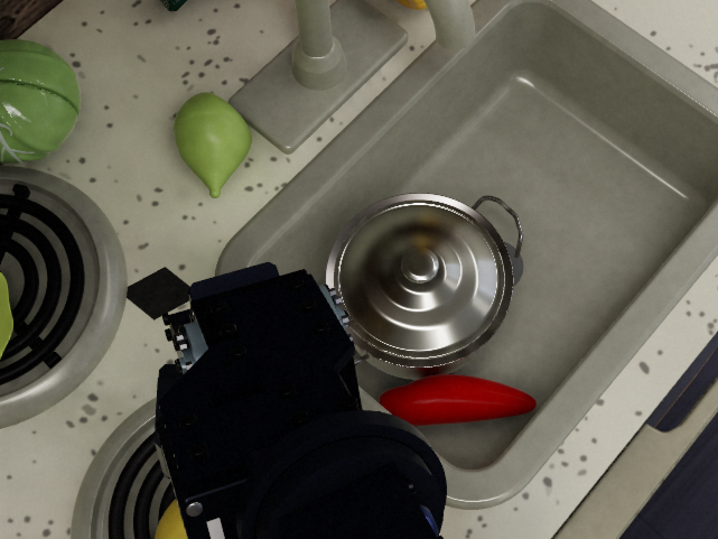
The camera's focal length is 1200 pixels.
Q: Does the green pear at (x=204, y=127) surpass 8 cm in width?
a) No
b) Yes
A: a
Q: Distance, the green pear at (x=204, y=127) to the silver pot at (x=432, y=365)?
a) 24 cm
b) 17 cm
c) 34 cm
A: b
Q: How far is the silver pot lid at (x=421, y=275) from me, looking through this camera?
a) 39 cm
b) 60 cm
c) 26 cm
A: b
